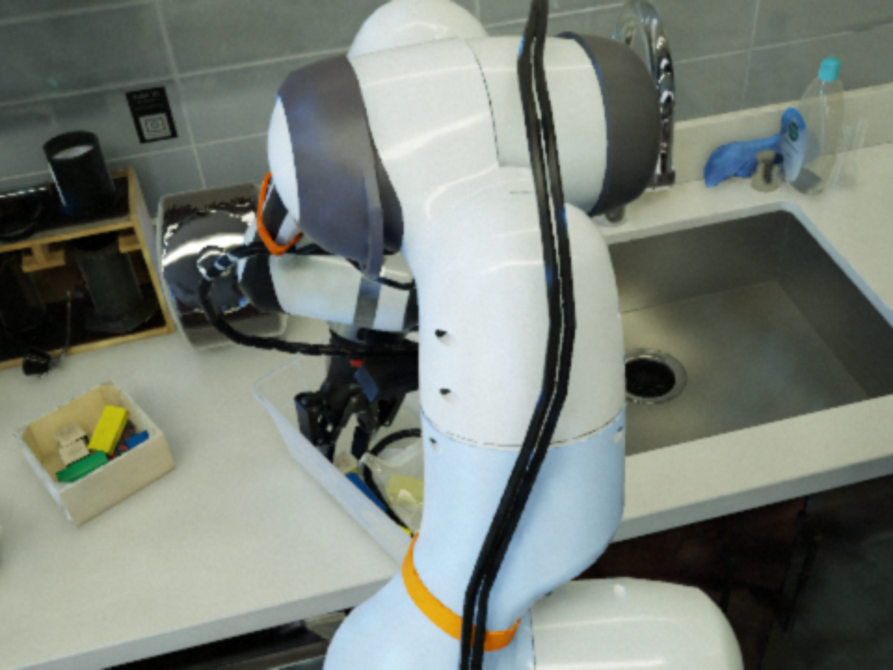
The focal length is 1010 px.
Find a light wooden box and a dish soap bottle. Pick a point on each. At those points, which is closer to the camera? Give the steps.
Light wooden box: pixel (43, 449), depth ≈ 122.0 cm
Dish soap bottle: pixel (802, 168), depth ≈ 152.7 cm
Depths: 122.0 < 152.7
Closer: light wooden box
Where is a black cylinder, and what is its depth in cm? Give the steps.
Location: (79, 188)
Edges: (72, 132), (93, 215)
Size in the image = √((93 - 72)² + (215 - 132)²) = 86 px
Actual size ≈ 10.7 cm
Depth = focal length × actual size / size in the image = 1010 × 10.7 / 86 = 125.7 cm
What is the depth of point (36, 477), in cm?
121.2
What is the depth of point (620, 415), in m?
0.523
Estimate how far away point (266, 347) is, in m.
0.974
